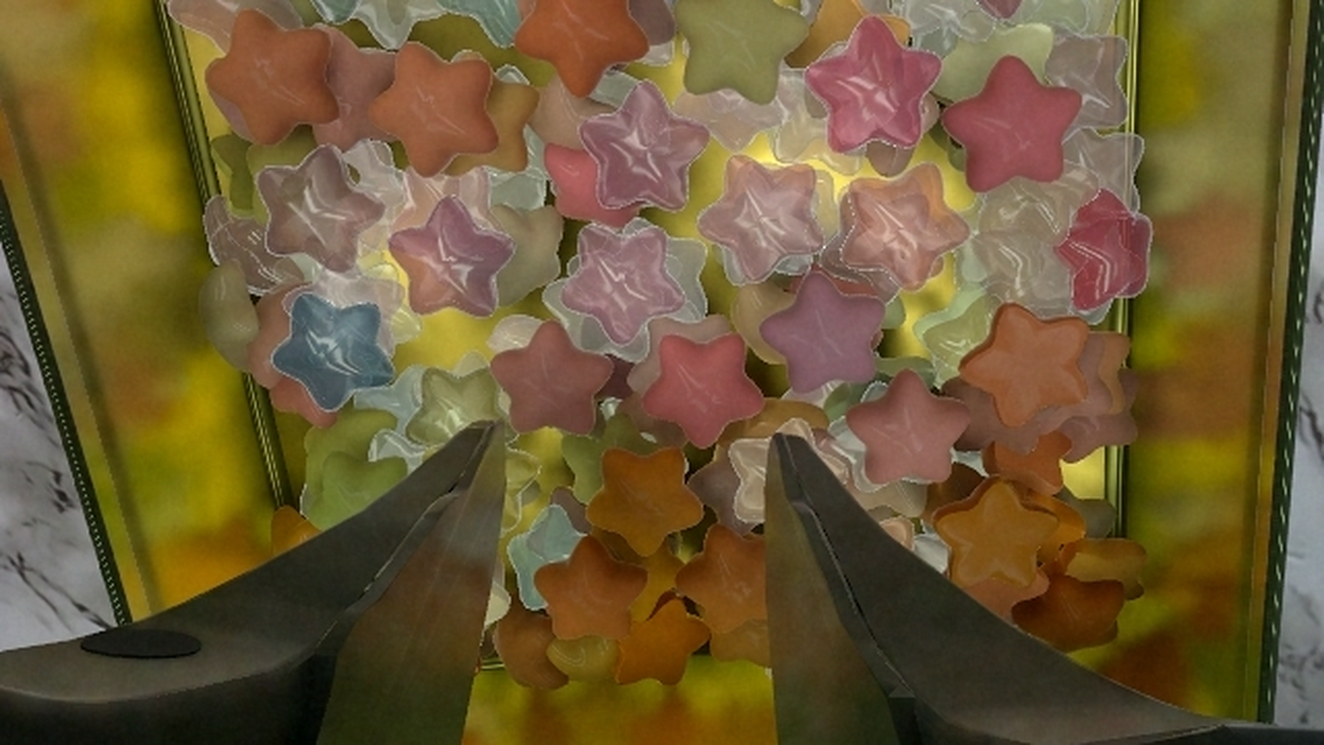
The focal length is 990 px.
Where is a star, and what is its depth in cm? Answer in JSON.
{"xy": [632, 485], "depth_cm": 16.7}
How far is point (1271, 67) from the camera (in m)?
0.13
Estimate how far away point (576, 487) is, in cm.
18.1
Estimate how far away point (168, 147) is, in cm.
17.2
